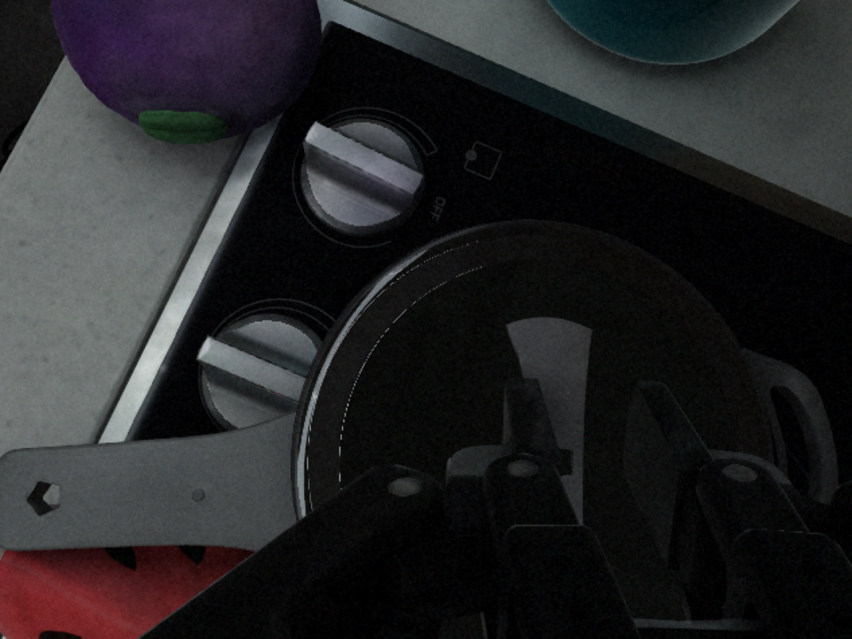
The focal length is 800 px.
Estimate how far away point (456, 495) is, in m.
0.13
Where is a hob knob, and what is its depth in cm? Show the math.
Position in the image: (347, 191)
Edges: (362, 118), (362, 236)
Size in the image = 236 - 118 = 118 px
True size ~ 4.1 cm
Depth = focal length * true size / size in the image = 800 * 4.1 / 118 = 27.8 cm
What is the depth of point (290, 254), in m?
0.27
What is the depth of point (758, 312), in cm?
28.4
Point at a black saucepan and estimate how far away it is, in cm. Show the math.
Position in the image: (178, 486)
Edges: (137, 439), (152, 546)
Size in the image = sqrt((152 - 137)**2 + (546 - 439)**2) = 108 px
True size ~ 2.5 cm
Depth = focal length * true size / size in the image = 800 * 2.5 / 108 = 18.5 cm
